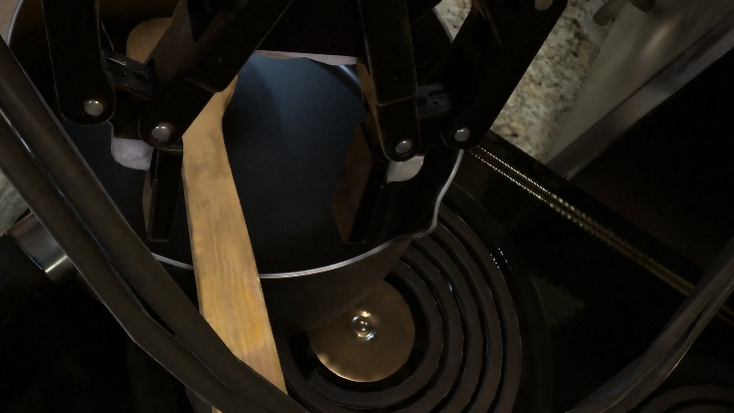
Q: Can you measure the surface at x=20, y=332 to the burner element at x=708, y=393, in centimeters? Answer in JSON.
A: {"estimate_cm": 38.3}
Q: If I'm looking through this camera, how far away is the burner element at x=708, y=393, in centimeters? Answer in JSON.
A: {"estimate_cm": 48.9}
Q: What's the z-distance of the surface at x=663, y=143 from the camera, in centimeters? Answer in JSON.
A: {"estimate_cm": 52.7}
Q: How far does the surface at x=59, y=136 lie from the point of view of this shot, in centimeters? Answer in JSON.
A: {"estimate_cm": 10.0}
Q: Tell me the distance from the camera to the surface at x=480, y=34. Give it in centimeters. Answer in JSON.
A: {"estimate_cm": 25.5}
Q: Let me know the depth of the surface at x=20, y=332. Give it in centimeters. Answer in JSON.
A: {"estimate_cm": 38.8}
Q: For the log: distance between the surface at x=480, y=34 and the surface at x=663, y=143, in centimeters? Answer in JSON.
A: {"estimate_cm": 31.3}
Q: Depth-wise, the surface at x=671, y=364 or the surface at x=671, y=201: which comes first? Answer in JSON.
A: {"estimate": "surface at x=671, y=364"}
